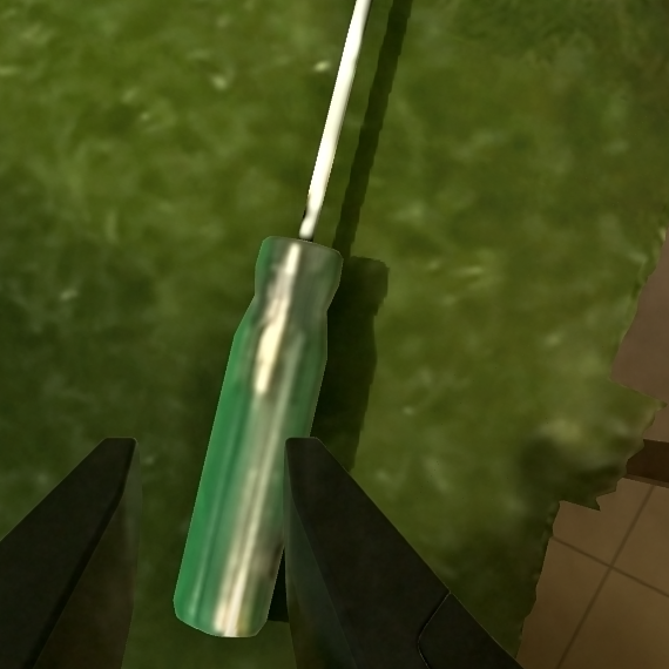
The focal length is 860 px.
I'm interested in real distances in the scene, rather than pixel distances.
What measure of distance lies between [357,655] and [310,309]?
12.8 centimetres

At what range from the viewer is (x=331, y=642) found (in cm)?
7.6

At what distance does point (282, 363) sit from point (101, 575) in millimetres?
106

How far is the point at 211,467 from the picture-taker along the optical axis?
189 millimetres

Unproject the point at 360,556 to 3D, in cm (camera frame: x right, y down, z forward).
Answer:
(0.2, 2.1, 8.1)

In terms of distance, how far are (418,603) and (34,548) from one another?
0.118 ft

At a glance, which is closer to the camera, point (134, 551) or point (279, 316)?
point (134, 551)

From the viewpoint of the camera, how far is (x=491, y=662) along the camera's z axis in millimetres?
68

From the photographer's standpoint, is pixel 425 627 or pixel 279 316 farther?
pixel 279 316

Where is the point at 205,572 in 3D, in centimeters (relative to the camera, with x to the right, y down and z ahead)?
(-2.9, 5.3, 18.7)

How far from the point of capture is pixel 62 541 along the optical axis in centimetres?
8.0

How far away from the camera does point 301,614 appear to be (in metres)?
0.09

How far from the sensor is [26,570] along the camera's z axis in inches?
2.96

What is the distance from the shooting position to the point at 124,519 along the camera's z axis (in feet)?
0.30

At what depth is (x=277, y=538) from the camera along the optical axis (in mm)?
190

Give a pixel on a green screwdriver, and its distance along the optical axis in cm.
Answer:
(218,587), 18.5 cm
